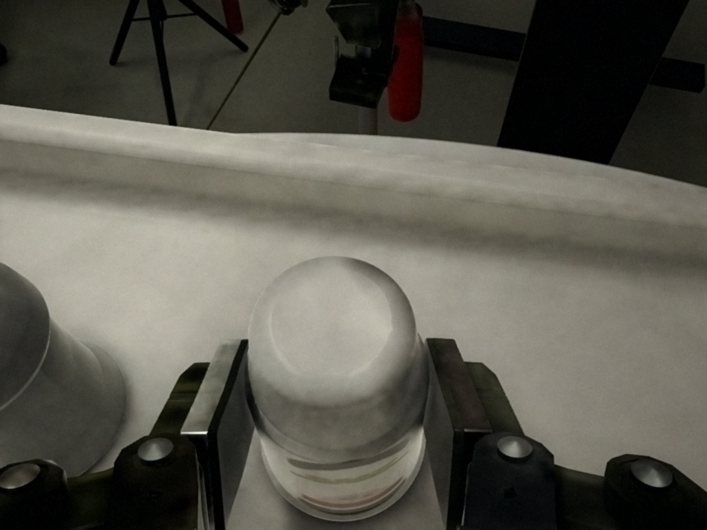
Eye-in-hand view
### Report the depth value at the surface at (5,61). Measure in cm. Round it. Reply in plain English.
From the viewpoint of this photo, the surface at (5,61) is 135cm away.

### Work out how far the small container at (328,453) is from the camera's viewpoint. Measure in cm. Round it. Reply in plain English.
Looking through the camera, the small container at (328,453) is about 11cm away.

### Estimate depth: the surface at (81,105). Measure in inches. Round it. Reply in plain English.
From the viewpoint of this photo, the surface at (81,105) is 50in away.

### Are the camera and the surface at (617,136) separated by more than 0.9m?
no

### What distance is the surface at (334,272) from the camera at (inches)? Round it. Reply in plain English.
Seen from the camera, the surface at (334,272) lies at a depth of 4in.

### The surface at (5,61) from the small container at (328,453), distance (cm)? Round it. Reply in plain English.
The Euclidean distance from the surface at (5,61) to the small container at (328,453) measures 154cm.

